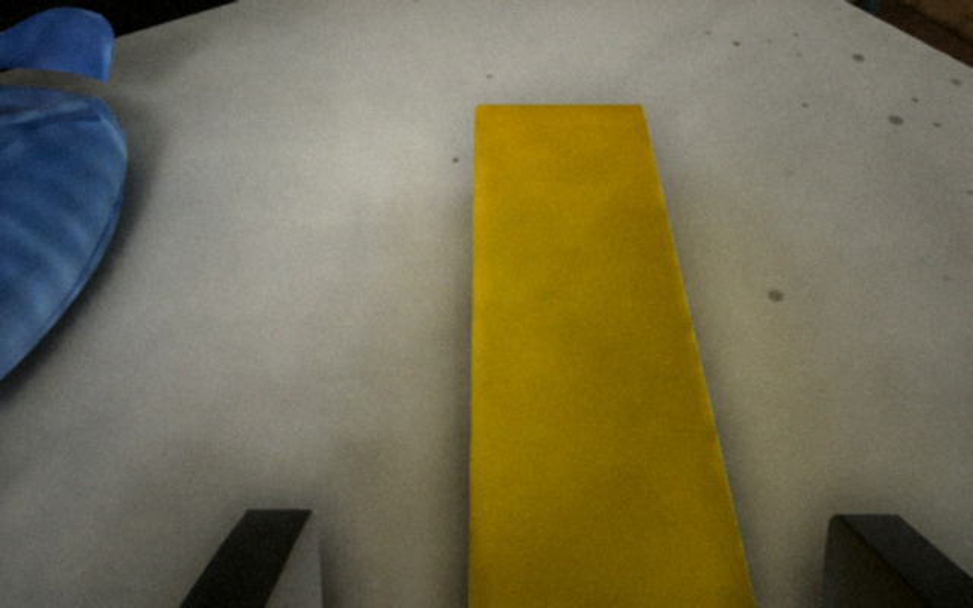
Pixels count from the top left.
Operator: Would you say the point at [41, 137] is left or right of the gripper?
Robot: Left
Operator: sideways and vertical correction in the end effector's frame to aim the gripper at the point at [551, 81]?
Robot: Right by 0.5 cm, up by 6.3 cm
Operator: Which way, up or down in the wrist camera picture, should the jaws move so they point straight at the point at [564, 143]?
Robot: Up
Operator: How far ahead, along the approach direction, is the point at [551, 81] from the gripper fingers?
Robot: Approximately 8.7 cm
